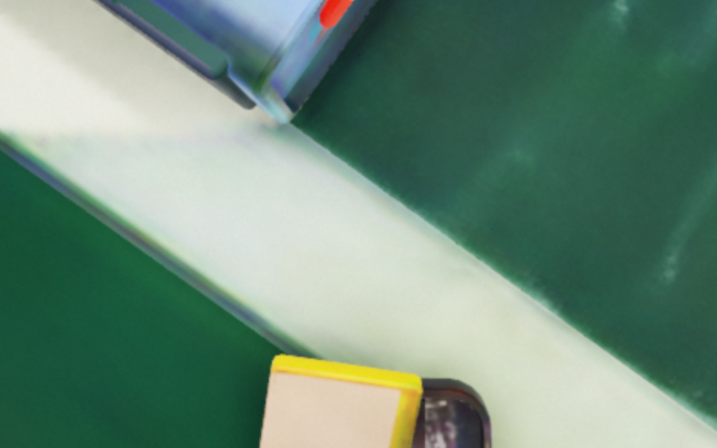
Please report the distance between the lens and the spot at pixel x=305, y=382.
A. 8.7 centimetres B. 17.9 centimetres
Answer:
B. 17.9 centimetres
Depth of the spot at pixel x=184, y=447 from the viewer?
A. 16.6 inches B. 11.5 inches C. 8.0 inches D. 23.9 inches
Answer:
C. 8.0 inches
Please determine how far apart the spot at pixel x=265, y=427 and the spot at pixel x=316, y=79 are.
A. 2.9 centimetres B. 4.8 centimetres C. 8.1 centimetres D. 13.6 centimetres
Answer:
C. 8.1 centimetres
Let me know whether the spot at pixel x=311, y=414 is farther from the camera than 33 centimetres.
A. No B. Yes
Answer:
A. No
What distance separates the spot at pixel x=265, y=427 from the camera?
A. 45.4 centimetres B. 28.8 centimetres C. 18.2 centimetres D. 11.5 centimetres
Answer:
C. 18.2 centimetres
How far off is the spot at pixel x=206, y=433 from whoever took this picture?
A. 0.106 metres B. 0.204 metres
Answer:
B. 0.204 metres
